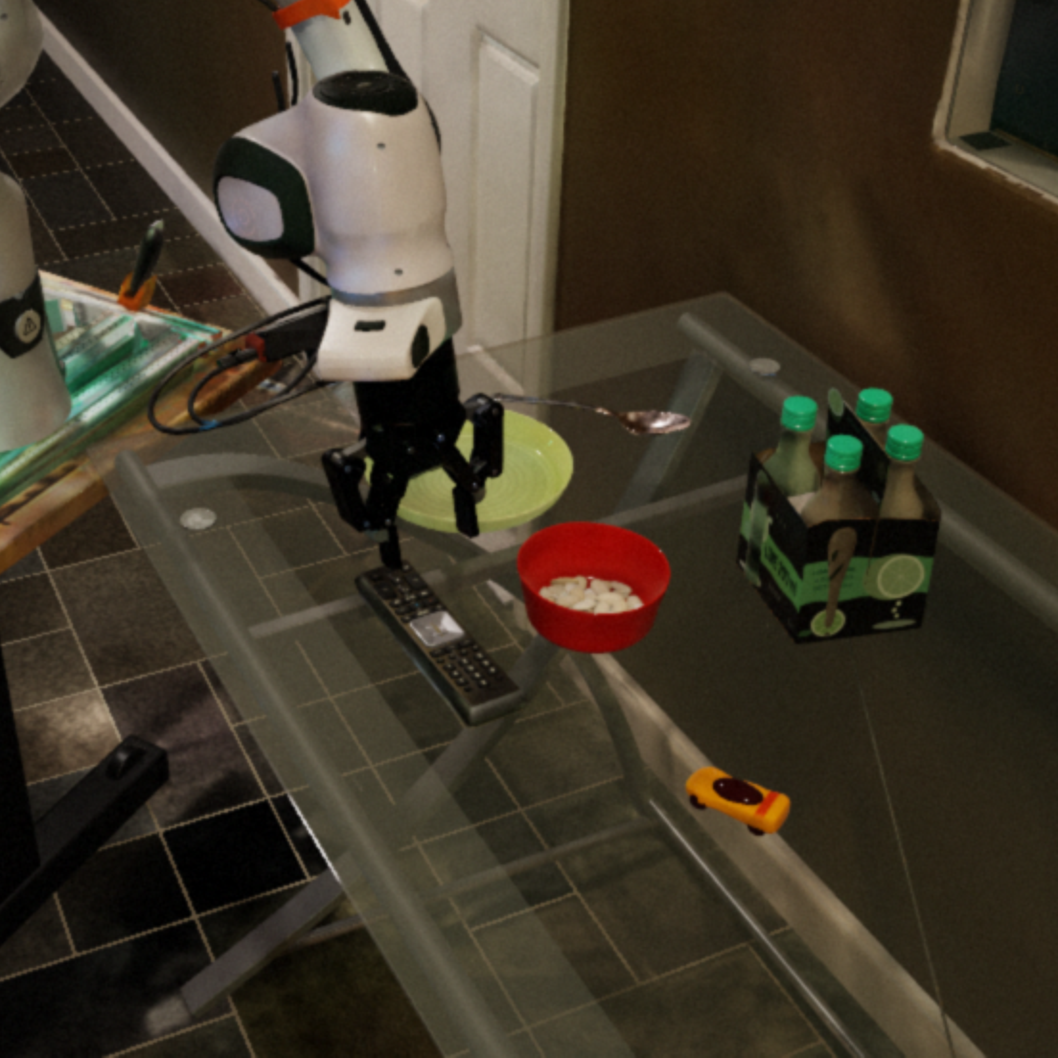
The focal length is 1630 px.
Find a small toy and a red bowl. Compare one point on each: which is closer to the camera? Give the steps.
Small toy: at (761, 821), depth ≈ 109.3 cm
Red bowl: at (581, 635), depth ≈ 124.0 cm
Comparison: 109.3 < 124.0
Answer: small toy
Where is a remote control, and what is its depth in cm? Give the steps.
Position in the image: (382, 593)
Opposite edges: (414, 664), (462, 624)
Span in the image = sqrt((462 - 414)^2 + (664 - 624)^2) = 62 px
Real span ≈ 4.7 cm
Depth = focal length * real span / span in the image = 1630 * 4.7 / 62 = 123.6 cm
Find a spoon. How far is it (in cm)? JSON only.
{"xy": [664, 424], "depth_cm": 152.4}
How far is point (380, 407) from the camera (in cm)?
114.1
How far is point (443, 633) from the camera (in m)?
1.238
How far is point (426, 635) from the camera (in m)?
1.236
